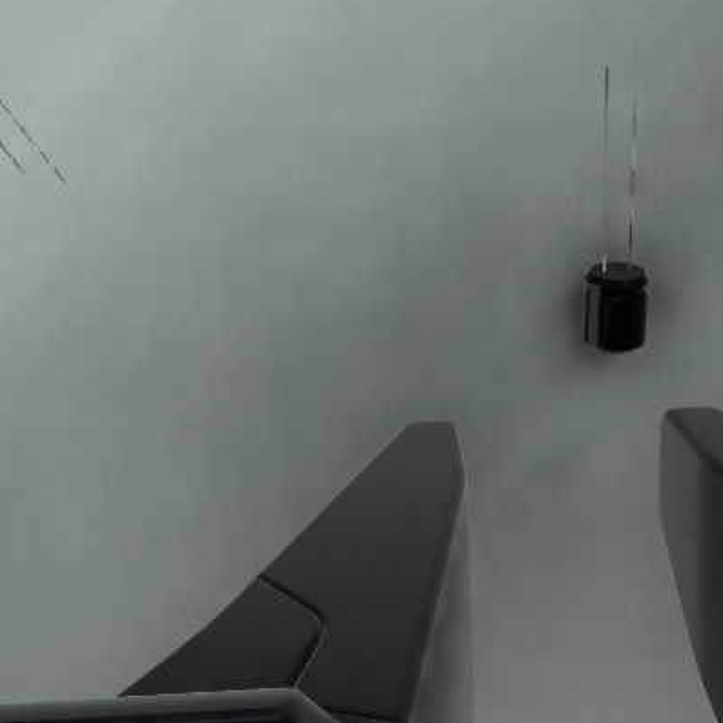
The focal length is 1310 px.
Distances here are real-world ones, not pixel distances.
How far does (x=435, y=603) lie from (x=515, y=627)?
83mm

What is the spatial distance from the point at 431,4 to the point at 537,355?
3.8 cm

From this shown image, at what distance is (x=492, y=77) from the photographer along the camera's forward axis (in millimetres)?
126

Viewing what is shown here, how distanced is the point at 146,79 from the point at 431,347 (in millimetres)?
40

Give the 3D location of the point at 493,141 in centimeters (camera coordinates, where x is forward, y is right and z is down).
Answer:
(12.8, 1.3, -2.2)

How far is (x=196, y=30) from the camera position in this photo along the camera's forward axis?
12.4 centimetres

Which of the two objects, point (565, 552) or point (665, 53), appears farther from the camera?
point (565, 552)

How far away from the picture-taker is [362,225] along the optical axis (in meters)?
0.132

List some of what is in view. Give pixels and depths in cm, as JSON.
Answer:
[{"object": "capacitor", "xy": [623, 287], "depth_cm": 12.7}]

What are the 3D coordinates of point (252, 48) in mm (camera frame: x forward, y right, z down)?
(125, -11, -30)

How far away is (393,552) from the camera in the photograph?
78mm

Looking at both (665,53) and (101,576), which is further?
(101,576)

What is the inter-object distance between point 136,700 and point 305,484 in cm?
10.8

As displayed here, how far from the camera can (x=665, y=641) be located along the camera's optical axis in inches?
5.98

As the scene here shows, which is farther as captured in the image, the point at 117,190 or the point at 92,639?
the point at 92,639

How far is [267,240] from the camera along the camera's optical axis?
13.3 centimetres

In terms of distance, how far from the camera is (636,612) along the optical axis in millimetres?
150

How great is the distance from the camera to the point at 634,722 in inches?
6.16
